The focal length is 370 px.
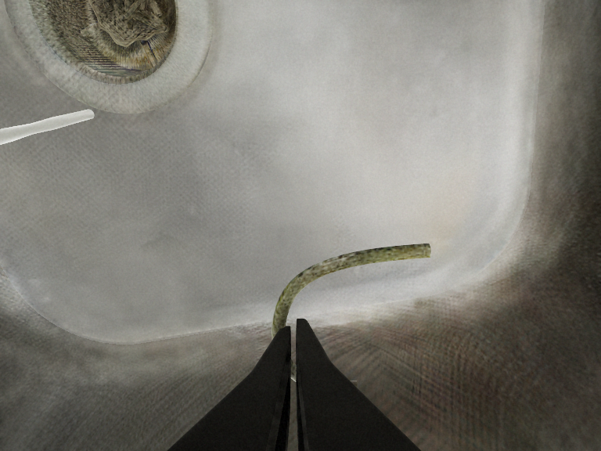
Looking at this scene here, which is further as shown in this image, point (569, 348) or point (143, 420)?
point (143, 420)

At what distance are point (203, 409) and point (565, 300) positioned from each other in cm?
19.6

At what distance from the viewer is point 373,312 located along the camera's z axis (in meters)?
0.225

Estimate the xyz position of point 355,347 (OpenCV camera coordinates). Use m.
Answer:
(0.033, 0.072, 0.216)

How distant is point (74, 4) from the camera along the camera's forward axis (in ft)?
0.611

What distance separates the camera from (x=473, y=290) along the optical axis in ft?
0.718

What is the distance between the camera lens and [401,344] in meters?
0.212

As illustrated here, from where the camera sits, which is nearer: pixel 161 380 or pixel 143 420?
pixel 143 420

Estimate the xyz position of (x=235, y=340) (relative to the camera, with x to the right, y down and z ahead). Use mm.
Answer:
(-40, 72, 229)

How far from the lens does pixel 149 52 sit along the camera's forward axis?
19.4 centimetres

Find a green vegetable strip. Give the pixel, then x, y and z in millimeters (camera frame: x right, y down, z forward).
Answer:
(419, 249), at (33, 7, 103)

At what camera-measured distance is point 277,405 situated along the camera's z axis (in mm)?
75

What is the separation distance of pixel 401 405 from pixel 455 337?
0.055 m

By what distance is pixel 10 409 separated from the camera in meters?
0.195

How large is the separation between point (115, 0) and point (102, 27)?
15 millimetres

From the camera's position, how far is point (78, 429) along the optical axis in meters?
0.198

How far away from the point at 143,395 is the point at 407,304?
16.6 centimetres
